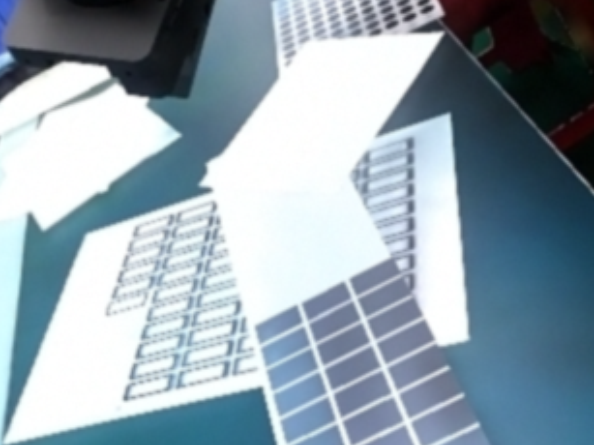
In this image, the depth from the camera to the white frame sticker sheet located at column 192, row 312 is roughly 49.8 cm.
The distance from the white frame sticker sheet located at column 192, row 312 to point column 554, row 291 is 18.7 cm.
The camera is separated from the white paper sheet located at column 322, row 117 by 58.2 cm.
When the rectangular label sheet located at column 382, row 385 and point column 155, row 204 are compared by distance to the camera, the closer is the rectangular label sheet located at column 382, row 385.
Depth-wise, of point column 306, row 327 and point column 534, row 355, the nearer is point column 534, row 355.
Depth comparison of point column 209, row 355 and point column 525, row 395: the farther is point column 209, row 355.
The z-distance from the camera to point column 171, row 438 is 43.8 cm.
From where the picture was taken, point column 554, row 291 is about 40.4 cm away.
